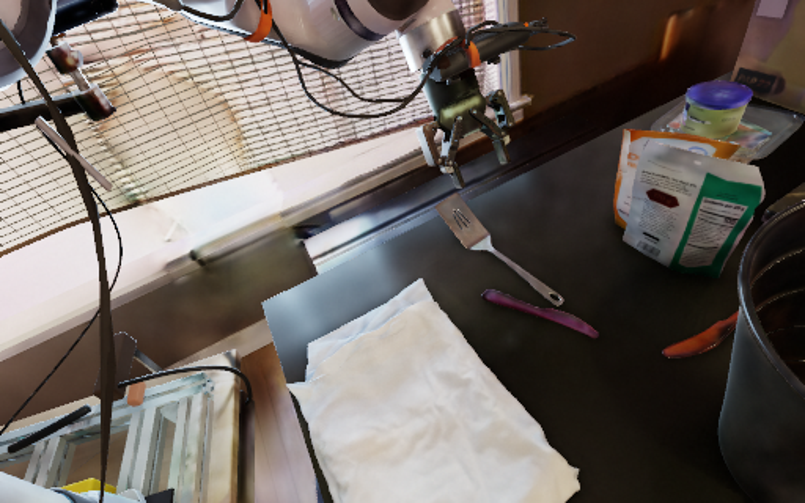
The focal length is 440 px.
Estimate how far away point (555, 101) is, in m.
1.590
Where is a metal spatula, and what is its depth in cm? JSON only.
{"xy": [477, 234], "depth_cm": 80.3}
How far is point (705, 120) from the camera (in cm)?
75.1
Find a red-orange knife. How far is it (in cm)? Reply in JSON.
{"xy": [673, 351], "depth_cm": 59.4}
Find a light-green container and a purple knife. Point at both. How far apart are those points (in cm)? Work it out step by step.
Light-green container: at (705, 121), depth: about 75.2 cm
Purple knife: at (587, 330), depth: about 63.9 cm
Gap across the image: about 41.4 cm
Depth gap = 75.2 - 63.9 = 11.3 cm
Distance = sqrt(gap across the image^2 + depth gap^2) = sqrt(41.4^2 + 11.3^2) = 42.9 cm
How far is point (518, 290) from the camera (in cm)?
71.4
